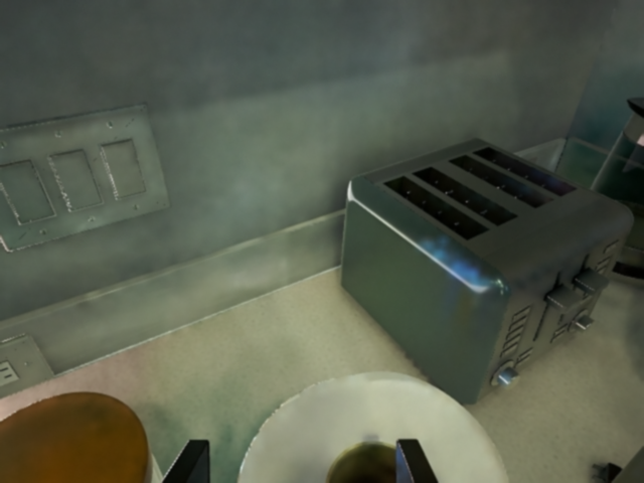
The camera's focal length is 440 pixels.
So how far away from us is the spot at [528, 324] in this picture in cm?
47.3
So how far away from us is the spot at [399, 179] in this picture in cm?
55.5
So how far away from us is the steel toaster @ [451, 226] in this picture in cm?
51.3
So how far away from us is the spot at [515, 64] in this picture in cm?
69.5
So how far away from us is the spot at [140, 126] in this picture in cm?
44.7
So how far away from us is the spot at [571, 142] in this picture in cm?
86.9
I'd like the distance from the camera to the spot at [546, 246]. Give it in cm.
44.3
